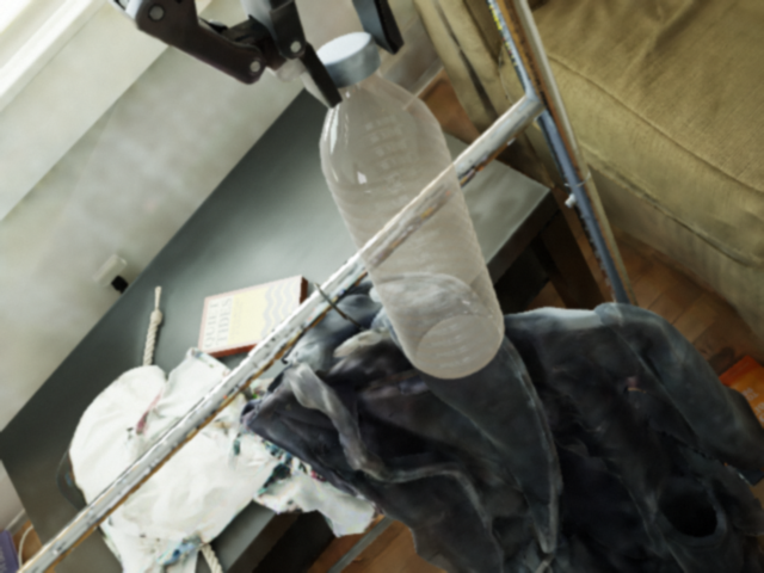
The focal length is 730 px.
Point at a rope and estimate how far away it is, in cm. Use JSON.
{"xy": [152, 331], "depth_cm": 122.9}
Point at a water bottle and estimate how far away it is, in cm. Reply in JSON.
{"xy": [458, 309], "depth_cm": 39.9}
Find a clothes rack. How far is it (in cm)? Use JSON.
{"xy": [544, 105], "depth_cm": 56.9}
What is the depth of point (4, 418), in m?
1.609
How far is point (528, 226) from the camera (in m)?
1.030
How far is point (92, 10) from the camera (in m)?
1.157
